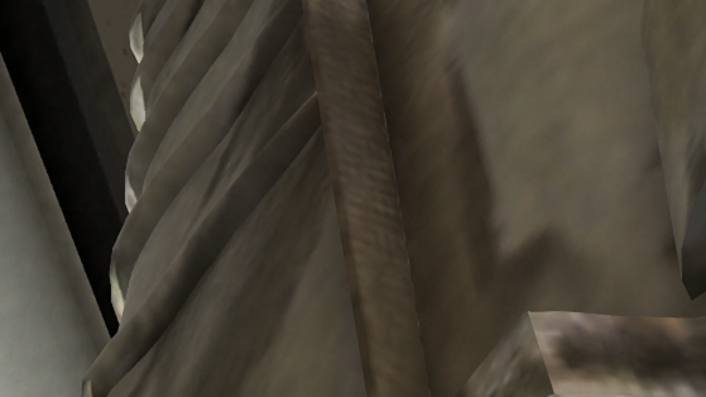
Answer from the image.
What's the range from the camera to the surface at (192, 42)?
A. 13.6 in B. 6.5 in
A. 13.6 in
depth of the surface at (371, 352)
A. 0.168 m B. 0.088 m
A. 0.168 m
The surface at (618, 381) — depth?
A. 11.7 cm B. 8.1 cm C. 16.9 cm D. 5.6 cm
A. 11.7 cm
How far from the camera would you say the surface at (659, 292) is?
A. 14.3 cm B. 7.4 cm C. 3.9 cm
A. 14.3 cm
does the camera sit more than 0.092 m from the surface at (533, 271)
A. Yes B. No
A. Yes
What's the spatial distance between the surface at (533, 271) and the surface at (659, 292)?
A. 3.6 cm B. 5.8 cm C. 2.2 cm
C. 2.2 cm
